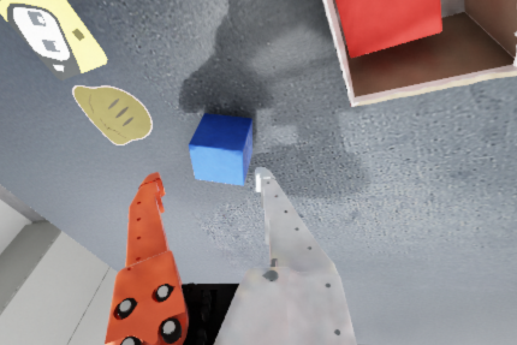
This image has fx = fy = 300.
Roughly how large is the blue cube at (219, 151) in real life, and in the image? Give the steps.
Real size: about 3.9 cm
Edges: (216, 181), (224, 115)
Apparent size = sqrt((224 - 216)^2 + (181 - 115)^2) = 66 px
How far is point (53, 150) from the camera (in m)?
0.232
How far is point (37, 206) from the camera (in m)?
0.298
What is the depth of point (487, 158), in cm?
16.5
